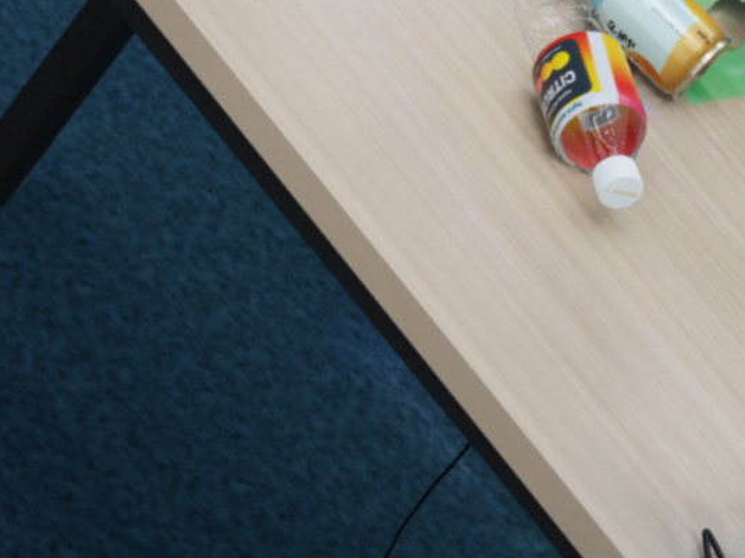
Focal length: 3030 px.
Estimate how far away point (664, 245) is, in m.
2.116
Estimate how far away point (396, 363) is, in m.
3.109
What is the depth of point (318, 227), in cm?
191.1
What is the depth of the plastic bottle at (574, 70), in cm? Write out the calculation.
Real size: about 6.8 cm
Edge pixels: (533, 85), (625, 54)
Apparent size = sqrt((625 - 533)^2 + (85 - 54)^2) = 97 px
Distance from the camera = focal length * real size / apparent size = 3030 * 6.8 / 97 = 212.4 cm
